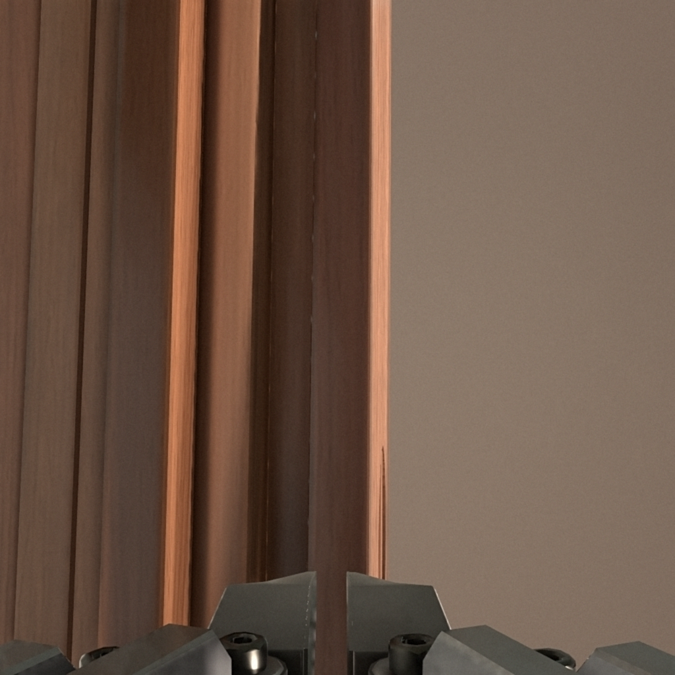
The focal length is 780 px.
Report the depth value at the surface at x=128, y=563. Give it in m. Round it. approx. 0.17 meters
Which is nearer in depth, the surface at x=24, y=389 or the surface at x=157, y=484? the surface at x=157, y=484
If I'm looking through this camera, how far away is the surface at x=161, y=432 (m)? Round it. approx. 0.17 meters
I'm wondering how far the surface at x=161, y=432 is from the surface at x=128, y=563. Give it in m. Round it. approx. 0.03 meters
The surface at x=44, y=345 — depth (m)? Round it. approx. 0.20 meters
